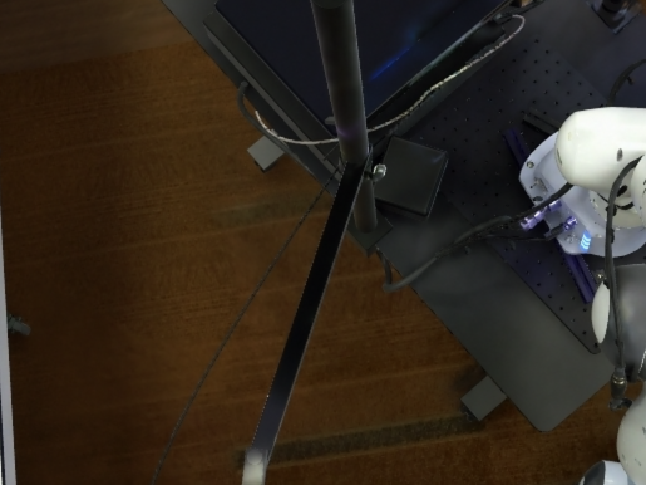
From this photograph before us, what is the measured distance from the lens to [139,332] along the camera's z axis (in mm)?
2562

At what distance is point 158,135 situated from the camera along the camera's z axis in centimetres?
266.4

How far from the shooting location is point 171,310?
2.568 metres

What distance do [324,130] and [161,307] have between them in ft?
3.340

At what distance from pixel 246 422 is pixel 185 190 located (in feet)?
1.962

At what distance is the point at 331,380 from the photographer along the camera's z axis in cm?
251.2

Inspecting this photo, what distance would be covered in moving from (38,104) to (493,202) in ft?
4.736

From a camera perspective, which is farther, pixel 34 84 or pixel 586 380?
pixel 34 84

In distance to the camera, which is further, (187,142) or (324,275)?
(187,142)

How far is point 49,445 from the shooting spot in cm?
251.7

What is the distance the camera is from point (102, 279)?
102.15 inches

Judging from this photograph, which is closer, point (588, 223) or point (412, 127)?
point (588, 223)

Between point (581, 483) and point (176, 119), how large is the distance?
158.1cm

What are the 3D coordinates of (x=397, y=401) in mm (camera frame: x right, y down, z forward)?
(174, 374, 2493)

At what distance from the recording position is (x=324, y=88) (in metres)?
1.620

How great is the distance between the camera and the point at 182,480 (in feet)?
8.145

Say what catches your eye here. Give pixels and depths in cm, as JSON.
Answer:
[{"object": "small computer", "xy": [412, 182], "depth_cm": 168.4}]

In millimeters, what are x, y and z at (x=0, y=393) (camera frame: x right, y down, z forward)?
(-566, 266, 1819)
